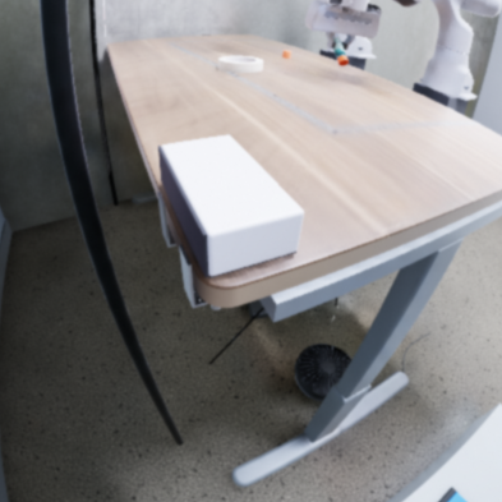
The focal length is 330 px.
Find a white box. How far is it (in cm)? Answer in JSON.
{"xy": [217, 185], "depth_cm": 24.8}
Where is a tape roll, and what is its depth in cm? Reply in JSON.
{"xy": [224, 63], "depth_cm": 74.8}
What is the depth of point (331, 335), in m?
1.167
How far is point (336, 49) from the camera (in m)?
0.760
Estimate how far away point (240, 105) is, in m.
0.541
